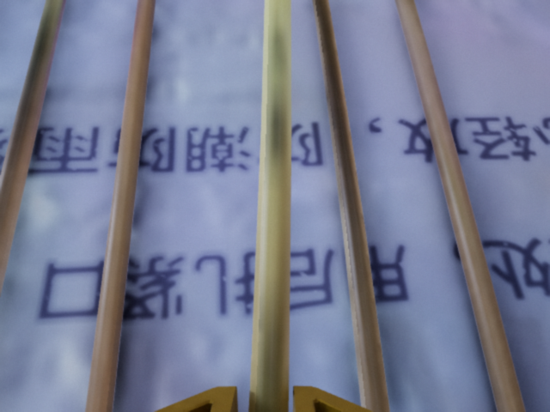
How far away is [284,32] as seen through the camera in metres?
0.12

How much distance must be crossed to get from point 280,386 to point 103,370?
6.6 centimetres

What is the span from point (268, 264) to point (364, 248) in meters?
0.06

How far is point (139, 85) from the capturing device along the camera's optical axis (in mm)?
169

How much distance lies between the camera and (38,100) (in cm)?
16.4

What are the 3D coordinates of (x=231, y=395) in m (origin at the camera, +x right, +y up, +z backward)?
(-0.009, -0.037, -0.081)

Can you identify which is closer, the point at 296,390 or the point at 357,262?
the point at 296,390

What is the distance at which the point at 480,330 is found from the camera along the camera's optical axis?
13.6 centimetres

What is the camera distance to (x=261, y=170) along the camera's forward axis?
0.10 m

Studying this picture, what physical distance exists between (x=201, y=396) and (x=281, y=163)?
0.06 m

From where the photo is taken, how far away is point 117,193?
0.15m

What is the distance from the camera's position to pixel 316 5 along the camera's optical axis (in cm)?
19.4

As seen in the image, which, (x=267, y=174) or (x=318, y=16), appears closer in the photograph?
(x=267, y=174)

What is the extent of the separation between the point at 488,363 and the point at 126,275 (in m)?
0.12

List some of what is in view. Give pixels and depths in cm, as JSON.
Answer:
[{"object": "thin stick", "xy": [278, 330], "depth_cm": 8.9}]

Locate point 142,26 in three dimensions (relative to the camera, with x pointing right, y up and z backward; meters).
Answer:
(-0.059, 0.080, -0.181)

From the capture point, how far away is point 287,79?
0.11 metres

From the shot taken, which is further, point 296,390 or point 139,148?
point 139,148
